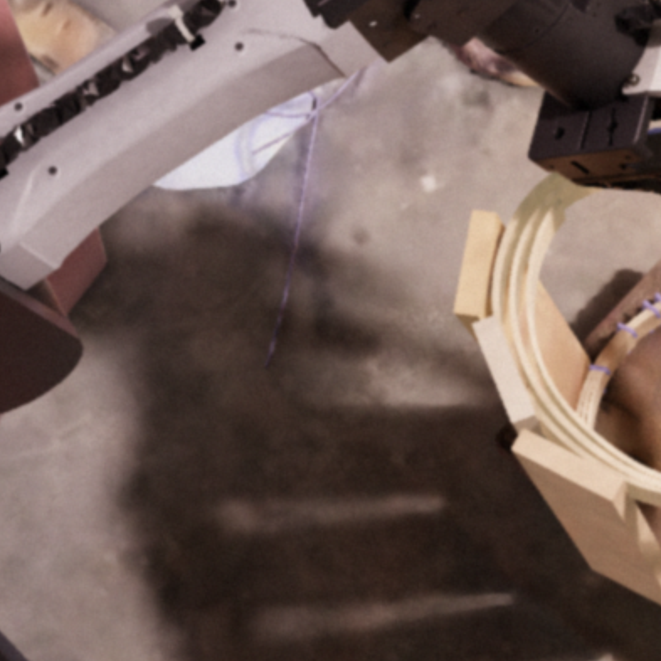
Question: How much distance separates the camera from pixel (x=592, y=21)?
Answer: approx. 1.25m

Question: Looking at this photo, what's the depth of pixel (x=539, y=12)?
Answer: approx. 1.23m

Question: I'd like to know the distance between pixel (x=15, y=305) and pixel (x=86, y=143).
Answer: approx. 0.08m

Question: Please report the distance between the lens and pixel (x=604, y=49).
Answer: approx. 1.25m

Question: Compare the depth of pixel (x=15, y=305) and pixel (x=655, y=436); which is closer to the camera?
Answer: pixel (x=15, y=305)

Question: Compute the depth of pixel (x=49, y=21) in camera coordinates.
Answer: approx. 1.83m

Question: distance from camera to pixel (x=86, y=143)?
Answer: approx. 1.17m

